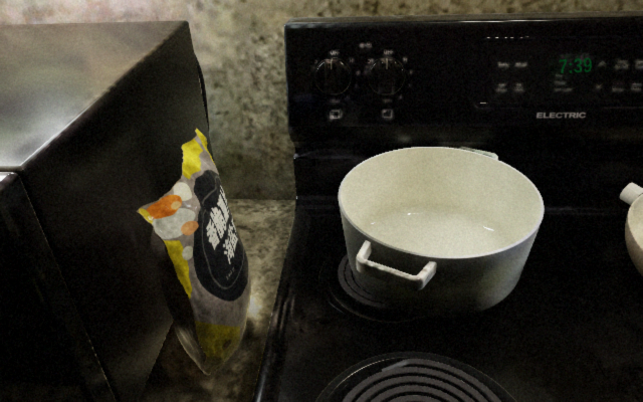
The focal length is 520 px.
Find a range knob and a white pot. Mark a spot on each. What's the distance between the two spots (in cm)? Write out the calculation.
Range knob: pixel (337, 70), depth ≈ 69.1 cm
White pot: pixel (411, 226), depth ≈ 75.6 cm
Offset in the image plane ≈ 23.8 cm
Depth offset = 75.6 − 69.1 = 6.5 cm
Distance = √(offset in the image plane² + depth offset²) = √(23.8² + 6.5²) = 24.7 cm
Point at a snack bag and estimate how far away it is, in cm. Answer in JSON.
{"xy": [203, 274], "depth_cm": 55.5}
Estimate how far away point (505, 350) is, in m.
0.58
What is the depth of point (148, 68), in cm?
62.0
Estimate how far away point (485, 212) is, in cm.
73.8
